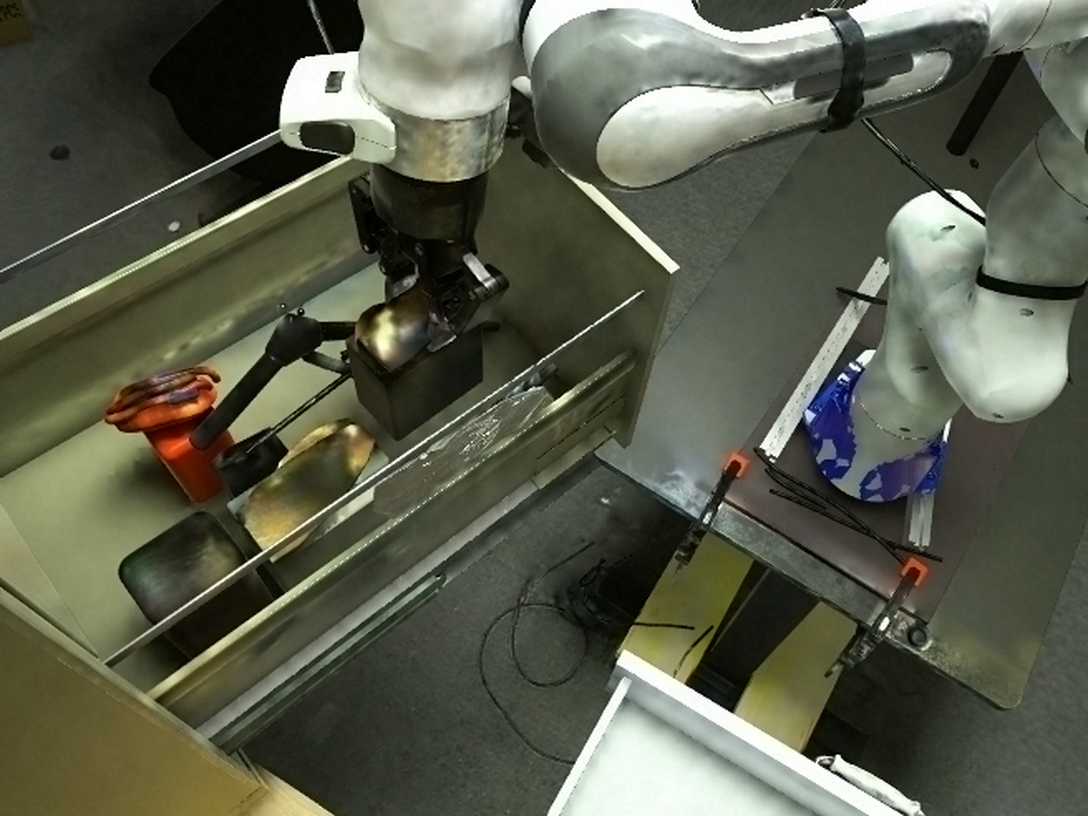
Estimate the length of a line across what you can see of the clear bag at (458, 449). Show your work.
Physical size ≈ 15.6 cm
Opposite edges: (375, 509), (545, 389)
Size in pixels = √((545 − 375)² + (509 − 389)²) = 208 px
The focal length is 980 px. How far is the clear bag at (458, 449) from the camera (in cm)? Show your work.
Depth = focal length × physical size / size in pixels = 980 × 15.6 / 208 = 73.5 cm
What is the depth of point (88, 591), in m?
0.85
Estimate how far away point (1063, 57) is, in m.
0.68
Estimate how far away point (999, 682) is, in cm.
116.8
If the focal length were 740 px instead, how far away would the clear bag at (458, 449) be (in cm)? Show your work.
Depth = focal length × physical size / size in pixels = 740 × 15.6 / 208 = 55.5 cm
